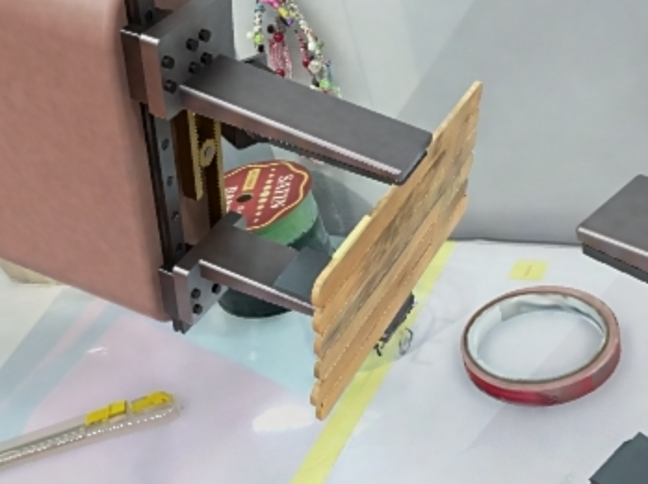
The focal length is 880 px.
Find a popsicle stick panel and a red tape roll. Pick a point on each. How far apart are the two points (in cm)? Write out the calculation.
Popsicle stick panel: at (426, 201), depth ~ 27.7 cm
Red tape roll: at (554, 394), depth ~ 44.3 cm
Difference across the image ~ 12.0 cm
Depth difference = 44.3 - 27.7 = 16.6 cm
Straight-line distance = sqrt(difference across the image**2 + depth difference**2) = sqrt(12.0**2 + 16.6**2) = 20.5 cm
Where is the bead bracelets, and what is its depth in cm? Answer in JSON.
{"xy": [292, 6], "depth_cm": 51.2}
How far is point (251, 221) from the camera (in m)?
0.537
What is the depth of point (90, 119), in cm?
27.2
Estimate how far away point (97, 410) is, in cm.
52.2
